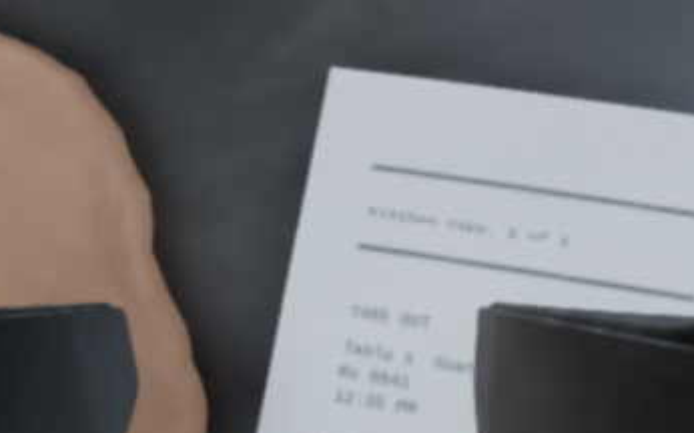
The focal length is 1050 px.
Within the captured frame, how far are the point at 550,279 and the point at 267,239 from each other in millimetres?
50

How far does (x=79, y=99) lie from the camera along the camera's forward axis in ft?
0.616

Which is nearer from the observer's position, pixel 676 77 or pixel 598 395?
pixel 598 395

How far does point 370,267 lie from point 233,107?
40mm

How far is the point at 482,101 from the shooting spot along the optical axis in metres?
0.183

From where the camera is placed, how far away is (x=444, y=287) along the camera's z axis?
0.179m

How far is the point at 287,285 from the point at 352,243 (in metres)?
0.013

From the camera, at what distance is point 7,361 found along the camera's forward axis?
0.250 ft

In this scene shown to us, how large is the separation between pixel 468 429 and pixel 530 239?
33 mm

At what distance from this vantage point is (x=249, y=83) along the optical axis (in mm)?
193

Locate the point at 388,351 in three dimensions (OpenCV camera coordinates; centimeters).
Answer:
(0.7, 2.3, 17.9)

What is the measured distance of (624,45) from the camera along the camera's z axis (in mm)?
183

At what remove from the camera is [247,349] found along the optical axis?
0.185 meters

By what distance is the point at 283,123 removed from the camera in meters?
0.190

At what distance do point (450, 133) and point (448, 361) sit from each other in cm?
3.9

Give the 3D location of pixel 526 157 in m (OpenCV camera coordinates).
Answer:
(0.031, -0.010, 0.180)

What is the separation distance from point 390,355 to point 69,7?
9.0 centimetres

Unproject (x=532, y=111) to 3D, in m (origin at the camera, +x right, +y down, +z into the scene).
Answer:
(0.032, -0.018, 0.181)

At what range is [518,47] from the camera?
18.6cm
